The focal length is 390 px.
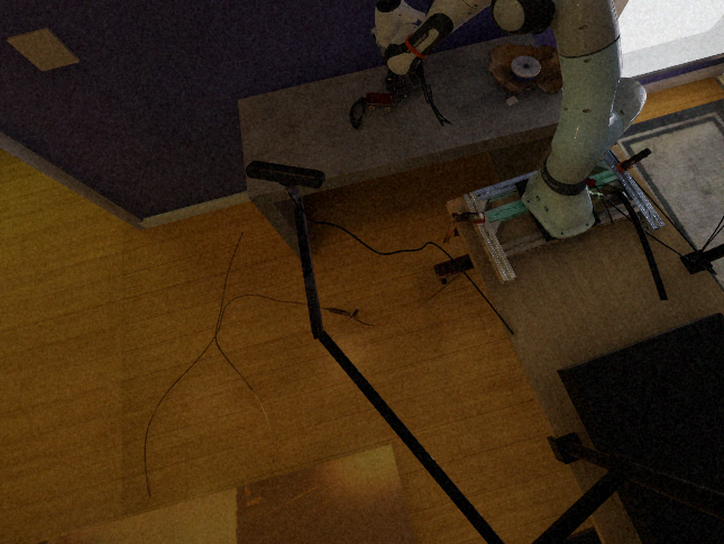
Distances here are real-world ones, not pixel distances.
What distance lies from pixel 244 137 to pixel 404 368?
123.1cm

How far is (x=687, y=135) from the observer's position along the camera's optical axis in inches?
80.23

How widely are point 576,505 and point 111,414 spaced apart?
199.8 centimetres

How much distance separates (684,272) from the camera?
1.111 meters

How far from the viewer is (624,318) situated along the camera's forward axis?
3.598 ft

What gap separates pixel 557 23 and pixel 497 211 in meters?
0.570

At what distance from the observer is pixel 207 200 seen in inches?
84.28

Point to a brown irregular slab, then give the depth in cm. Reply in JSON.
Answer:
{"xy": [553, 81], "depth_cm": 132.4}

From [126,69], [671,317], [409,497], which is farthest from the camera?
[409,497]

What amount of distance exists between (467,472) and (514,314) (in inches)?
37.45

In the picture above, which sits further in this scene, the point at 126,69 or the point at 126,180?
the point at 126,180

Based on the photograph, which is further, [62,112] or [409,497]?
[409,497]

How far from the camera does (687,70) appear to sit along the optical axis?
203.0 cm

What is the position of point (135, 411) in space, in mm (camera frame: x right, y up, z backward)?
(-1063, -636, -1979)

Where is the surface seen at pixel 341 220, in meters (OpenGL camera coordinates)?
(-0.108, 0.291, -2.126)

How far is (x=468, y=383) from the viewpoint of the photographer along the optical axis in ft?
6.070

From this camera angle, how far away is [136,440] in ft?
6.382

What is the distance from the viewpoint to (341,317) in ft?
6.527
